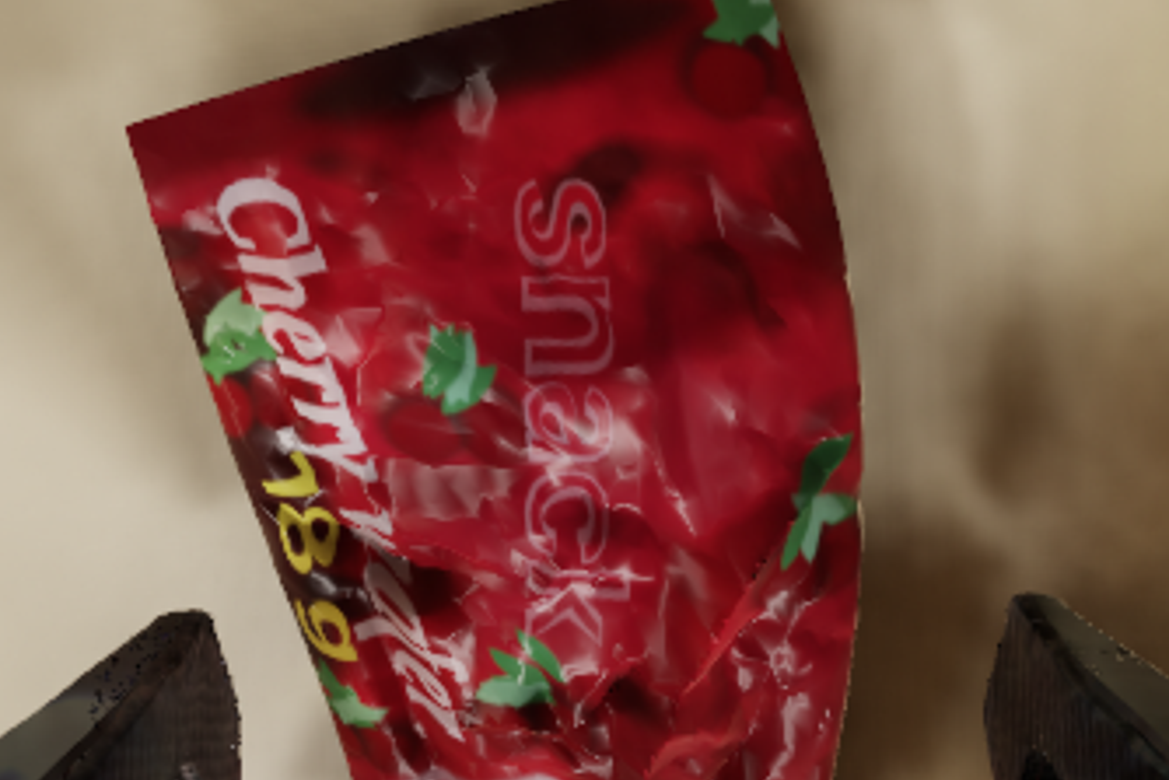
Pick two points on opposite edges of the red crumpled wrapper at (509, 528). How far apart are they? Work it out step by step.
True size ≈ 4.6 cm
Opposite edges: (276, 573), (863, 460)
Apparent size = √((863 - 276)² + (573 - 460)²) = 598 px
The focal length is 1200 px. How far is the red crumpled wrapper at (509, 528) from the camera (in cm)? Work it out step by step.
Distance = focal length × true size / apparent size = 1200 × 4.6 / 598 = 9.2 cm
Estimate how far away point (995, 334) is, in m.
0.10
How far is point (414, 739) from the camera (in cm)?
9.6
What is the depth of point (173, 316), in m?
0.10
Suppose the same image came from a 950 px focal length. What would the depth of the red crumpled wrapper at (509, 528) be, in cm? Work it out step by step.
Distance = focal length × true size / apparent size = 950 × 4.6 / 598 = 7.3 cm
